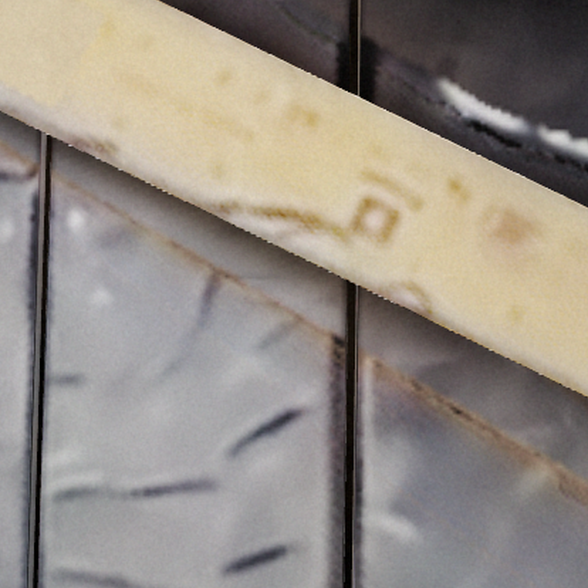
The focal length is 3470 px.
> Could you estimate how far the point at column 74, row 41 is from the camera? [cm]
Approximately 80.8 cm.
> Estimate the camera's range to the point at column 523, row 355. [cm]
Maybe 78.9 cm.
> From the camera, how far is the point at column 223, row 118? [cm]
80.2 cm or so.
> Range to the point at column 419, row 169? [cm]
Approximately 79.5 cm.
> What is the depth value of the point at column 533, row 345? [cm]
It's about 78.9 cm away.
> Tell me how far into the scene the point at column 108, row 161 sits, measured from the camera. [cm]
Roughly 80.5 cm from the viewpoint.
> So how far is the point at column 74, row 41 from the point at column 382, row 125? [cm]
About 7.5 cm.
> The point at column 382, row 125 is how far from the camera? [cm]
I'd estimate 79.7 cm.
